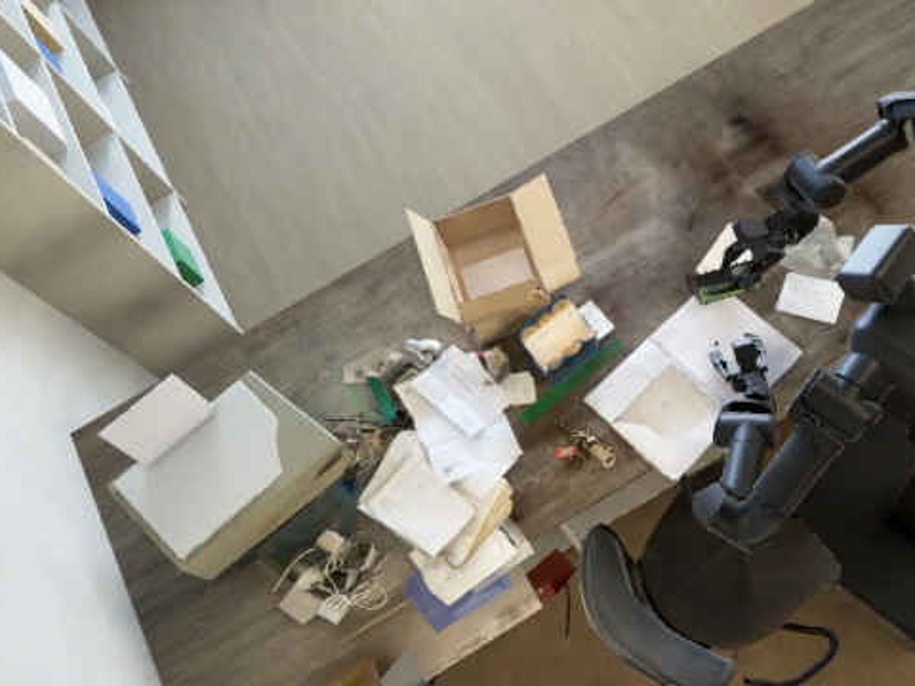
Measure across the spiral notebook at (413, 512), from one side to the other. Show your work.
Physical size ≈ 16.1 cm
Edge pixels: (394, 535), (440, 482)
Apparent size = √((440 - 394)² + (535 - 482)²) = 70 px
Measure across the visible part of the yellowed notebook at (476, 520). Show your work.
Physical size ≈ 22.9 cm
Edge pixels: (467, 561), (488, 466)
Apparent size = √((488 - 467)² + (561 - 466)²) = 97 px
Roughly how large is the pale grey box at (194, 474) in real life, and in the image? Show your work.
Physical size ≈ 44.4 cm
Edge pixels: (137, 521), (286, 400)
Apparent size = √((286 - 137)² + (521 - 400)²) = 192 px
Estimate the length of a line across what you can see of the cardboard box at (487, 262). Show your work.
Physical size ≈ 34.8 cm
Edge pixels: (429, 281), (567, 238)
Apparent size = √((567 - 429)² + (281 - 238)²) = 145 px
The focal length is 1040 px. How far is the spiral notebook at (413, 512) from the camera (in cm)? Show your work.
Distance from the camera = focal length · physical size / apparent size = 1040 · 16.1 / 70 = 239.2 cm
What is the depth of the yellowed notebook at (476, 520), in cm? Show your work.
Distance from the camera = focal length · physical size / apparent size = 1040 · 22.9 / 97 = 245.5 cm
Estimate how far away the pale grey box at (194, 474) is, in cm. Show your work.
Distance from the camera = focal length · physical size / apparent size = 1040 · 44.4 / 192 = 240.5 cm
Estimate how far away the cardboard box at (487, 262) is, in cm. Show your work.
Distance from the camera = focal length · physical size / apparent size = 1040 · 34.8 / 145 = 249.6 cm
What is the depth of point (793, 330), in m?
2.503
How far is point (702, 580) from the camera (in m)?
2.562
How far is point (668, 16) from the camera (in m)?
4.029
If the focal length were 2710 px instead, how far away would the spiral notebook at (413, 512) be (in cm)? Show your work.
Distance from the camera = focal length · physical size / apparent size = 2710 · 16.1 / 70 = 623.3 cm
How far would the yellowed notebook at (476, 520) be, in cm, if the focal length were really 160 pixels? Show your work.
Distance from the camera = focal length · physical size / apparent size = 160 · 22.9 / 97 = 37.8 cm
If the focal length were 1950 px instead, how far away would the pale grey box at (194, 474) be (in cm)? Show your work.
Distance from the camera = focal length · physical size / apparent size = 1950 · 44.4 / 192 = 450.9 cm
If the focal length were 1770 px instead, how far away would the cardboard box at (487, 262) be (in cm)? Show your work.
Distance from the camera = focal length · physical size / apparent size = 1770 · 34.8 / 145 = 424.8 cm
